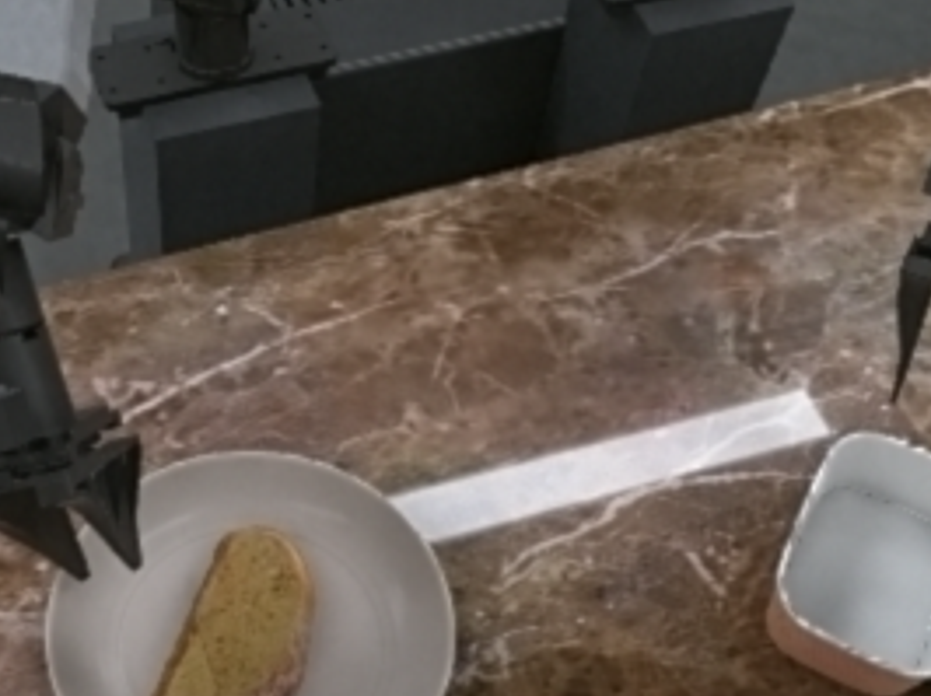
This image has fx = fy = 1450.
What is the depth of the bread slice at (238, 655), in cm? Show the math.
True size ≈ 8.0 cm
Edges: (182, 631), (300, 683)
Size in the image = sqrt((300 - 182)^2 + (683 - 631)^2) = 129 px
Distance = focal length * true size / size in the image = 1450 * 8.0 / 129 = 89.9 cm
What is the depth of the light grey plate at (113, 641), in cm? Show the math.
True size ≈ 25.2 cm
Edges: (45, 636), (455, 636)
Size in the image = 455 - 45 = 410 px
Distance = focal length * true size / size in the image = 1450 * 25.2 / 410 = 89.1 cm
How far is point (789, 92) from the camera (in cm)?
227.8
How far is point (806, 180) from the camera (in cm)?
115.7
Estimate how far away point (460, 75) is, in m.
1.40
